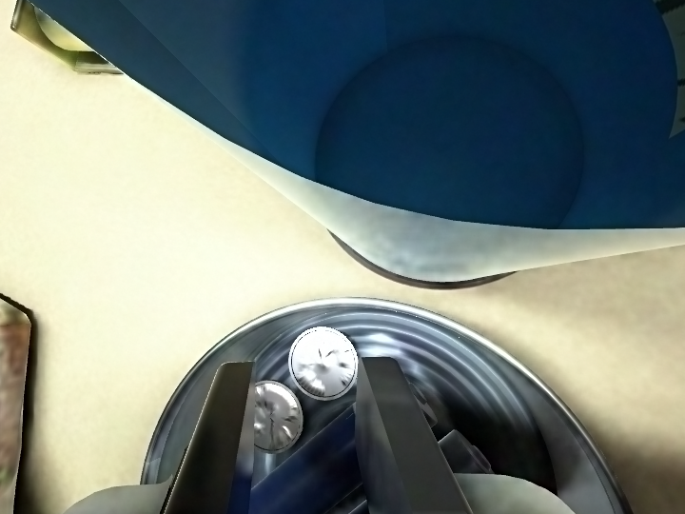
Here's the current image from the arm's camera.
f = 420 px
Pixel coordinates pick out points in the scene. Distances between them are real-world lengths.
1. How far is the spot at (201, 286) to the spot at (166, 389)?
1.2 in.
2. Which is further into the scene, the coin seen at (317, 359) or the spot at (620, 202)?
The coin seen at (317, 359).
3. Hey, which is nearer the camera, the spot at (571, 91) or the spot at (1, 96)?
The spot at (571, 91).
4. Does the spot at (166, 389) sit beyond the 8 in mark from the camera?
No.
5. Report the depth value at the spot at (201, 286).
4.8 in.
6. Let me know whether the spot at (548, 119) is farther from the camera than 2 in.
Yes.
